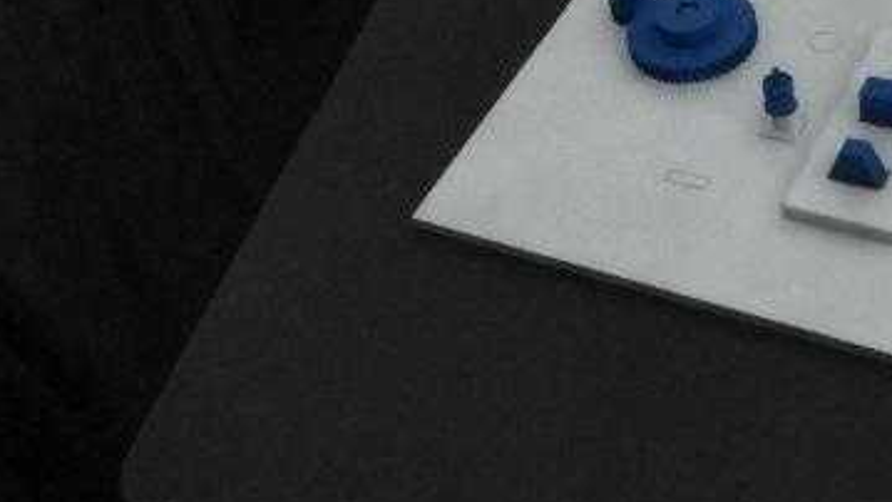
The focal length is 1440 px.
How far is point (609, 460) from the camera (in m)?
0.545
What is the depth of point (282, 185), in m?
0.700
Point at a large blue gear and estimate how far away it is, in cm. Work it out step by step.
Pixel: (721, 13)
Endpoints: (628, 47), (757, 21)
Size in the image = √((757 - 628)² + (47 - 21)²) = 132 px
Real size ≈ 6.2 cm
Depth = focal length × real size / size in the image = 1440 × 6.2 / 132 = 67.6 cm
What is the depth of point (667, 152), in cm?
64.5
